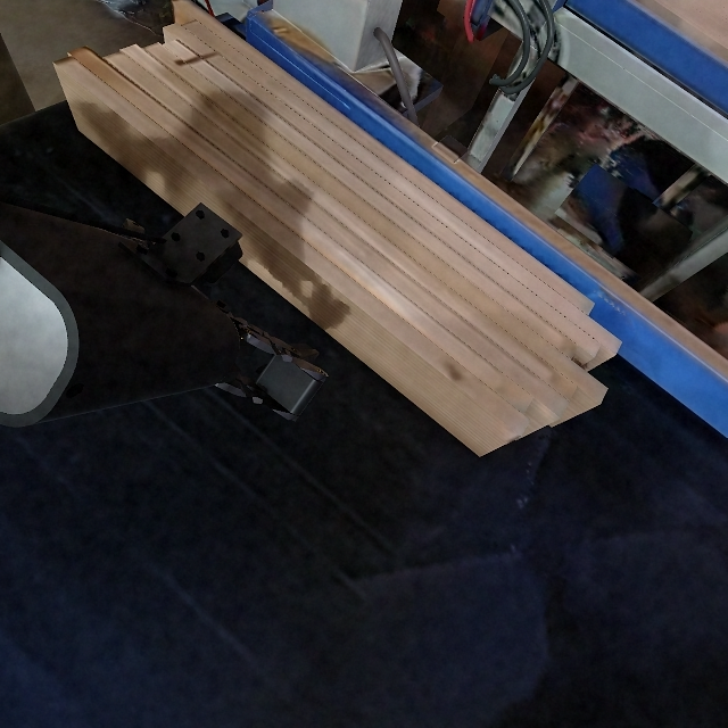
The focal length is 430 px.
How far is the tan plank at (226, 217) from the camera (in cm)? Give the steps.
Actual span ≈ 50.3 cm
Endpoints: (62, 87), (510, 442)
Span in the image = √((510 - 62)² + (442 - 87)²) = 572 px
Distance from the camera = focal length · actual span / span in the image = 430 · 50.3 / 572 = 37.8 cm
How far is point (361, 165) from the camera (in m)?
0.411
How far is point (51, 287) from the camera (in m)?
0.117
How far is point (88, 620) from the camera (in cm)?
27.0
